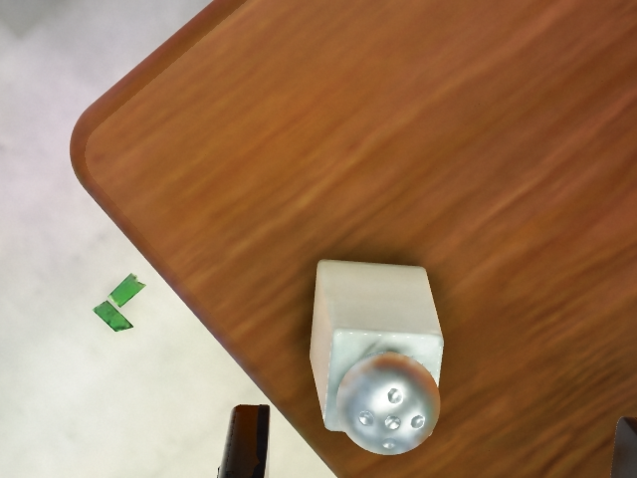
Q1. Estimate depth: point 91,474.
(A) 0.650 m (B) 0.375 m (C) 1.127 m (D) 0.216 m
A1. (C)

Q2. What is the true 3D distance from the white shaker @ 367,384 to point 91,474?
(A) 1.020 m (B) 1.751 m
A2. (A)

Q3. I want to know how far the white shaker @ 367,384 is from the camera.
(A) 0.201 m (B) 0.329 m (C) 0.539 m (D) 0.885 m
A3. (A)

